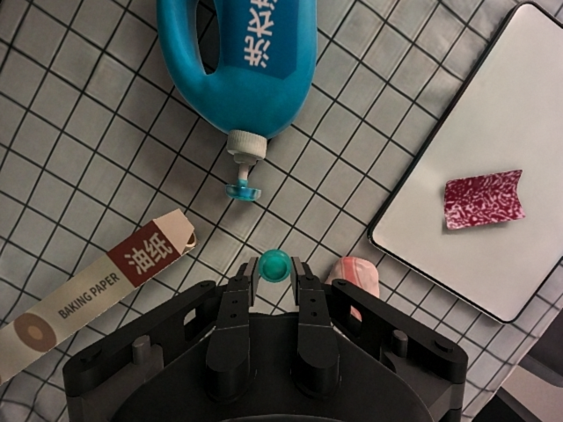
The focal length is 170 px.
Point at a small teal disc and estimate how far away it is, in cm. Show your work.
Pixel: (269, 263)
Edge pixels: (258, 265), (291, 265)
Span in pixels = 291 - 258 = 33 px
Actual span: about 2.7 cm
Distance = focal length * actual span / span in pixels = 170 * 2.7 / 33 = 13.9 cm
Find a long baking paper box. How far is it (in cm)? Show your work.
Pixel: (119, 279)
Edge pixels: (75, 276), (101, 313)
Span in pixels = sqrt((101 - 75)^2 + (313 - 276)^2) = 45 px
Actual span: about 4.2 cm
Distance = focal length * actual span / span in pixels = 170 * 4.2 / 45 = 15.9 cm
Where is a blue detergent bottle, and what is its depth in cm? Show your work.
Pixel: (275, 47)
Edge pixels: (167, 69), (314, 69)
Span in pixels = 314 - 167 = 147 px
Actual span: about 11.8 cm
Distance = focal length * actual span / span in pixels = 170 * 11.8 / 147 = 13.6 cm
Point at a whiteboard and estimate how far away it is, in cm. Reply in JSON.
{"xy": [473, 134], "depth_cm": 19.3}
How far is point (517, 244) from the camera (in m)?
0.209
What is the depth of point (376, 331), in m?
0.078
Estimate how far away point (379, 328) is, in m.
0.076
